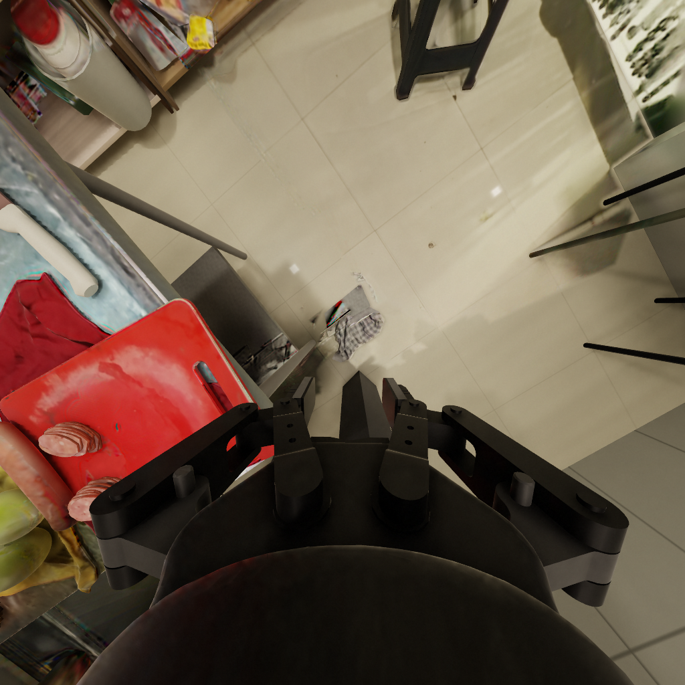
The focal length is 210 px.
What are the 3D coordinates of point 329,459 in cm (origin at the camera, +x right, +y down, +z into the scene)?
(-0.4, 3.9, 6.9)

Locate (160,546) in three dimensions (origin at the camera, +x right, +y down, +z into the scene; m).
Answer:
(-0.044, 0.050, 0.050)

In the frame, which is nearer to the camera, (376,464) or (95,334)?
(376,464)

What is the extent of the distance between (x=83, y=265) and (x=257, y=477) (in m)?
0.422

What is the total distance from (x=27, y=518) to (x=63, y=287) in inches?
13.95

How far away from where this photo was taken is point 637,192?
2.987 ft

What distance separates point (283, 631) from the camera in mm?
16

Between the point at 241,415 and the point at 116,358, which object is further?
the point at 116,358

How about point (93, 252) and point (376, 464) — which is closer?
point (376, 464)

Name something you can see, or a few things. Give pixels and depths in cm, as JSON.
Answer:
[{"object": "grey checkered cloth", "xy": [354, 336], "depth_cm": 117.5}, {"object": "knife", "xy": [65, 267], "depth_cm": 26.4}, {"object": "black plastic stool", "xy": [457, 58], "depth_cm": 84.3}, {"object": "grey flat sheet", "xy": [355, 307], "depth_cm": 114.4}]

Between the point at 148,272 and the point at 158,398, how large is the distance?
0.181 m

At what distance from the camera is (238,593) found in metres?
0.020

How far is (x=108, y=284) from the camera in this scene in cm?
28.6

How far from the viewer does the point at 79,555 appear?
1.180 feet

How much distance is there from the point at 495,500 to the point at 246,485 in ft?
0.252

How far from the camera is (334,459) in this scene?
69 millimetres

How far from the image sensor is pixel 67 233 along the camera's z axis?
27.6 cm

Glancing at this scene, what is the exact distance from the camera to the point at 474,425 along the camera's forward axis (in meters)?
0.088
